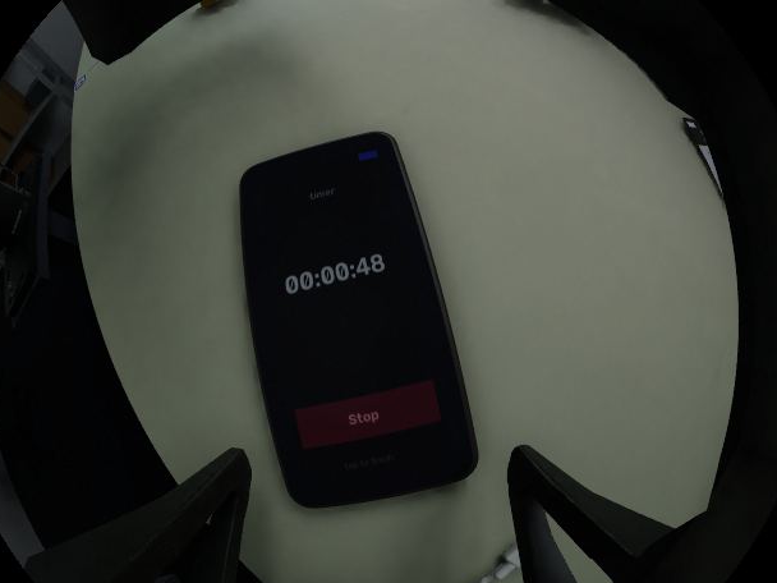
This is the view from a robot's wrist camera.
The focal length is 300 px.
How far do the arm's fingertips sit from the phone @ (327,224)? (in inches)
4 in
does the gripper need to shift left to line up with pixel (487,154)
Return a boolean.
False
the move, not forward, that aims the claw at pixel (118,225)? (in inches)
Left by 7 in, then up by 3 in
